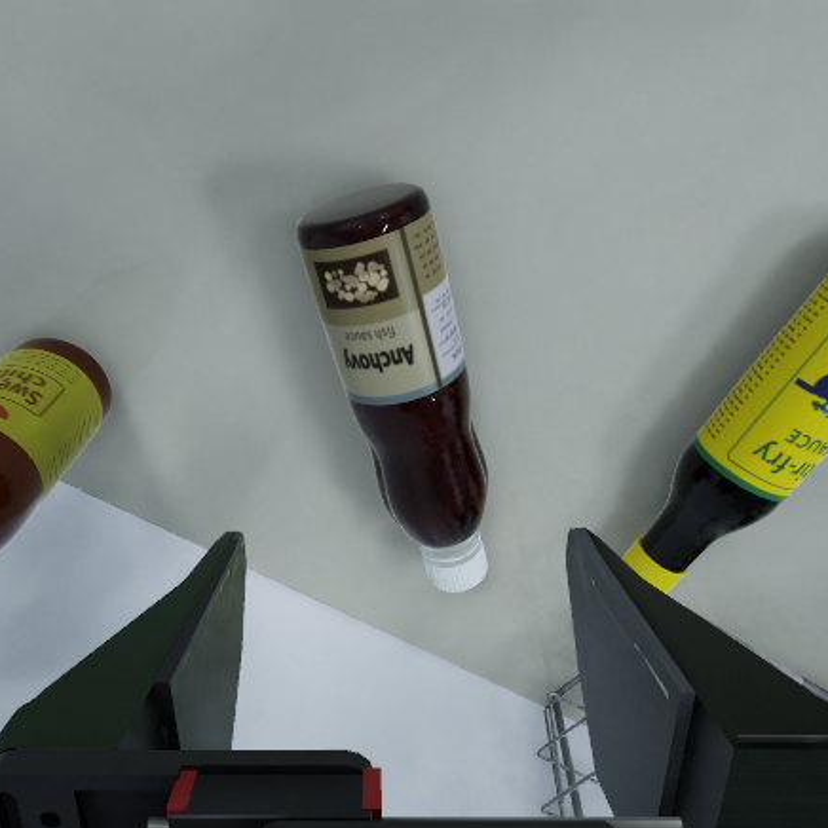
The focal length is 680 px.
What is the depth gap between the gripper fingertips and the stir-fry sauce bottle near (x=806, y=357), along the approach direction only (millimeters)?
102 mm ahead.
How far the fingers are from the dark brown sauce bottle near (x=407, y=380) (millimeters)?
It's 97 mm.
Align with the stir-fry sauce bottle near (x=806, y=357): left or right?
I'd say right.
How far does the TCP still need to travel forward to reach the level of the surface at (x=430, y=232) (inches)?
About 3.8 in along the axis.
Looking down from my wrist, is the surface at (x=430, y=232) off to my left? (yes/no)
no
